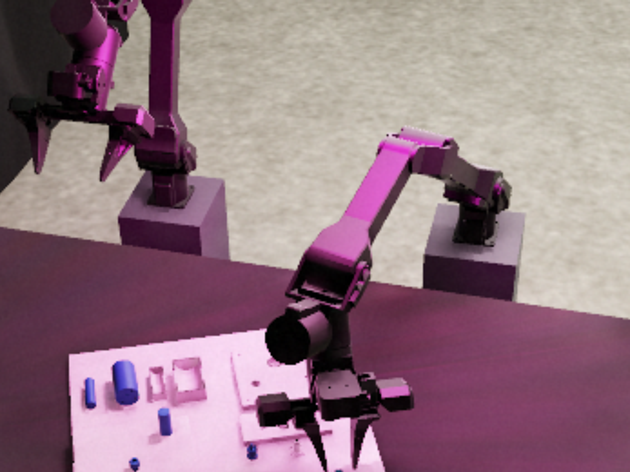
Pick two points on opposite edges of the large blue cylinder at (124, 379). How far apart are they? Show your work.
True size ≈ 6.5 cm
Opposite edges: (121, 359), (128, 405)
Size in pixels = √((128 − 121)² + (405 − 359)²) = 47 px
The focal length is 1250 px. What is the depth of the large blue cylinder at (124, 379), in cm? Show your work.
Depth = focal length × true size ÷ size in pixels = 1250 × 6.5 ÷ 47 = 172.9 cm
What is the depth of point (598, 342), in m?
1.740
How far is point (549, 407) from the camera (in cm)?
164.4
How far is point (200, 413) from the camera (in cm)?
165.7
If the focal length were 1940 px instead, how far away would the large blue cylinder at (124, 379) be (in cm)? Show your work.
Depth = focal length × true size ÷ size in pixels = 1940 × 6.5 ÷ 47 = 268.3 cm
